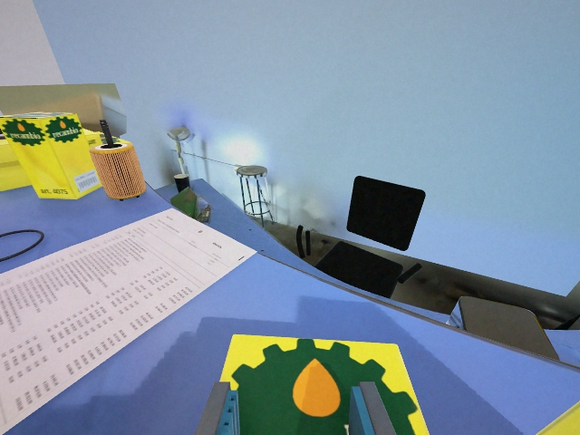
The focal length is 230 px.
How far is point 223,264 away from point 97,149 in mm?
317

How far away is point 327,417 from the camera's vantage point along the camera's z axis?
94mm

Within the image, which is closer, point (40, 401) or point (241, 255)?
point (40, 401)

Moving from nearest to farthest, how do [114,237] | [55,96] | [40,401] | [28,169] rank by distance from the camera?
1. [40,401]
2. [114,237]
3. [28,169]
4. [55,96]

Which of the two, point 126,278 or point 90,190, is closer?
point 126,278

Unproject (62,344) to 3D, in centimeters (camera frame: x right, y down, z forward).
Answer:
(-19.1, 10.7, 19.7)

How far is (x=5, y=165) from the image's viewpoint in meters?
0.46

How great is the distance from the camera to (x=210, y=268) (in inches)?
11.08

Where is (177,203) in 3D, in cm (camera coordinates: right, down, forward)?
(-57.7, -7.2, 120.1)

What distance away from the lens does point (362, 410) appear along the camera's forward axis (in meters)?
0.08

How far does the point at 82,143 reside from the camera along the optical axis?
0.44m

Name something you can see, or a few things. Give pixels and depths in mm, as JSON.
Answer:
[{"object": "white printed sheet", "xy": [52, 301], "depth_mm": 236}, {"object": "orange oil filter", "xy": [111, 168], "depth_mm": 403}]

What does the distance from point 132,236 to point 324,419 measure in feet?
1.13

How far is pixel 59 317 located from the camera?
0.721 feet

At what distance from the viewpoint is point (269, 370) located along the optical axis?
109 millimetres

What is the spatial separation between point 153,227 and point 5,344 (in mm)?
186

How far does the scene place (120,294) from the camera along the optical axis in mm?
245

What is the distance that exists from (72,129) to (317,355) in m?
0.56
